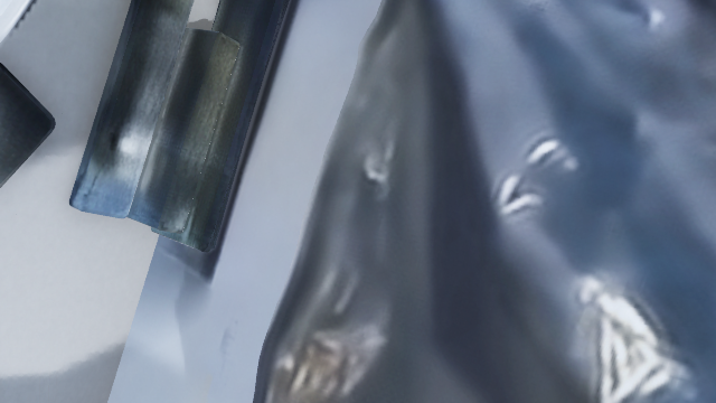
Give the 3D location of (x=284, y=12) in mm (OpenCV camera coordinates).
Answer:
(-38, -98, 341)

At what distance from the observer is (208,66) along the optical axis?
329 mm

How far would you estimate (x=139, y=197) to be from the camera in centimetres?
33.8

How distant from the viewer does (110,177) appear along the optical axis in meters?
0.319

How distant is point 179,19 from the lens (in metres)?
0.331

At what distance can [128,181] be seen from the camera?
0.328 meters

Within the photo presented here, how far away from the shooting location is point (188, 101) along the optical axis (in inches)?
13.05

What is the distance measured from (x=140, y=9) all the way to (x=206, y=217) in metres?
0.106

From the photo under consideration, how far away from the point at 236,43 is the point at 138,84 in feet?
0.179

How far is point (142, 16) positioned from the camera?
313 mm

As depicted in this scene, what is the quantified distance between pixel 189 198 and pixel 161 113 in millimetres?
47

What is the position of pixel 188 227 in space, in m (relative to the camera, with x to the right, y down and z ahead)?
(-0.088, 0.014, 0.342)

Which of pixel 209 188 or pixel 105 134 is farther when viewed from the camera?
pixel 209 188

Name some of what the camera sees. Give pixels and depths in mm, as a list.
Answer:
- dark elongated slab (104,172): 316 mm

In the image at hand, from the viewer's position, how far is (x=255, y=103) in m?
0.339

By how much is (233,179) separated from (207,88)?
0.047 m

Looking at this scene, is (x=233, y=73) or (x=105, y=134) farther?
(x=233, y=73)
